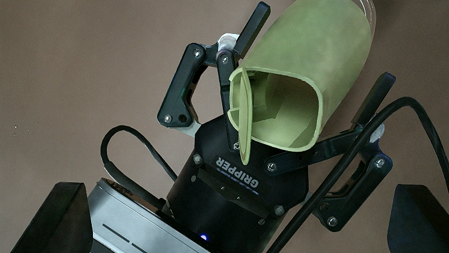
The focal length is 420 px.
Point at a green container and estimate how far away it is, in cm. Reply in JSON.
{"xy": [337, 32], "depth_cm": 24.3}
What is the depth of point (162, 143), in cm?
52.9
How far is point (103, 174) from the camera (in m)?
0.586
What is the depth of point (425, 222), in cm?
9.9
